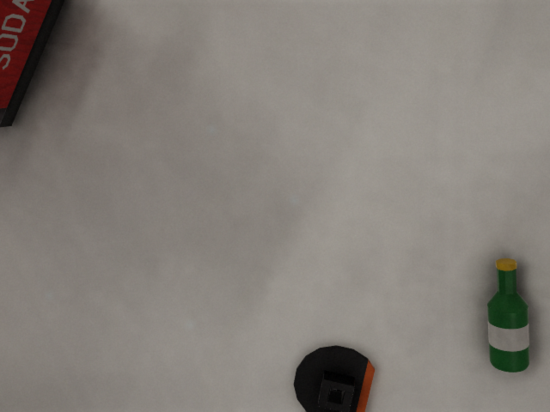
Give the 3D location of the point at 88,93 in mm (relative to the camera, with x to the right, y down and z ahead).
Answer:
(-115, -70, 319)

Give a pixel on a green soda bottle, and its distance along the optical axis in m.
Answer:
(504, 341), 0.293 m

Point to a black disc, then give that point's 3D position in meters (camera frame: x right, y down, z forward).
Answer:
(317, 395), at (0.028, 0.126, 0.339)

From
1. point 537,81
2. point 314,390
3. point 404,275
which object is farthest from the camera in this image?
point 314,390

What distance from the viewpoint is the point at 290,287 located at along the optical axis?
0.328 metres

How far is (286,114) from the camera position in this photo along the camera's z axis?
30.4cm

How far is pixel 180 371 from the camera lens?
0.354 meters

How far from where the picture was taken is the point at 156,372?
35.7 cm

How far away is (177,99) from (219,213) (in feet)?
0.245

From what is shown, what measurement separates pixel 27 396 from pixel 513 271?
1.132ft

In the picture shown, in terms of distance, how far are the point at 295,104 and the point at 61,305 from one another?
8.35 inches

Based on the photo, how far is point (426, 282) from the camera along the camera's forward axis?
0.314 metres

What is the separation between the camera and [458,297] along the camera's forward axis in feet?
1.028

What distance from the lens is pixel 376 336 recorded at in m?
0.327

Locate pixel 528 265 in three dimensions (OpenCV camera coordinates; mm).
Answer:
(151, 36, 302)

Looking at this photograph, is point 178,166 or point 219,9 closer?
point 219,9

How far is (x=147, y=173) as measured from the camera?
1.067ft

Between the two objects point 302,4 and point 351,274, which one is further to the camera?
point 351,274
